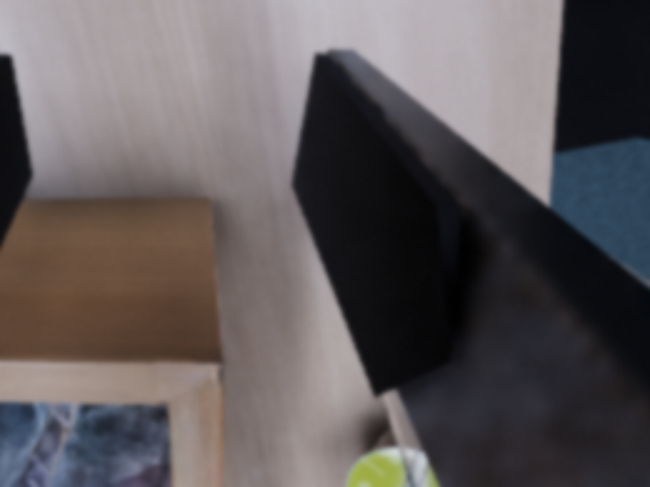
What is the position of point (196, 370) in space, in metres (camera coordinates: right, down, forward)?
(-0.029, 0.025, 0.097)

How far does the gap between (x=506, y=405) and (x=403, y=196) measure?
0.018 metres

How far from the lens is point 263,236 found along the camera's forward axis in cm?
17.2

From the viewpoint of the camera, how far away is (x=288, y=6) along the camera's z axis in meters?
0.131

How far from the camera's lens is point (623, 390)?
0.111 feet

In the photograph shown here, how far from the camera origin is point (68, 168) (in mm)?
137

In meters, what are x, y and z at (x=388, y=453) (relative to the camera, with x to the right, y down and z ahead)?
(0.015, 0.075, 0.211)

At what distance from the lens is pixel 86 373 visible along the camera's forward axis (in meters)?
0.092

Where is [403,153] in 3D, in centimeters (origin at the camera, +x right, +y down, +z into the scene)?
(0.6, -1.0, 4.9)

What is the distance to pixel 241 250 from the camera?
173 mm

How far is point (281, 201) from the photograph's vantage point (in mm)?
166

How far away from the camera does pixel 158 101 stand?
13.4cm

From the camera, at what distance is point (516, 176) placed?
7.22 inches
